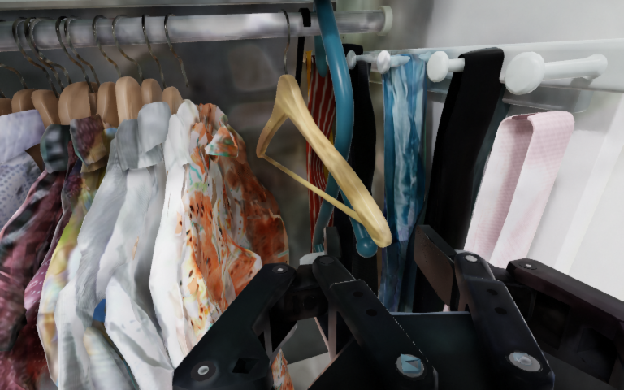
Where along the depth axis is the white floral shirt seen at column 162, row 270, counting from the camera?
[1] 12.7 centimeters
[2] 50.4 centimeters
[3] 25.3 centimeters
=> 3
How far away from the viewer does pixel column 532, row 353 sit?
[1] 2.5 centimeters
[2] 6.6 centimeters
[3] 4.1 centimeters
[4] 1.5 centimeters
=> 2
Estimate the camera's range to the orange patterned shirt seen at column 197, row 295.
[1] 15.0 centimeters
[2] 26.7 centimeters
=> 2
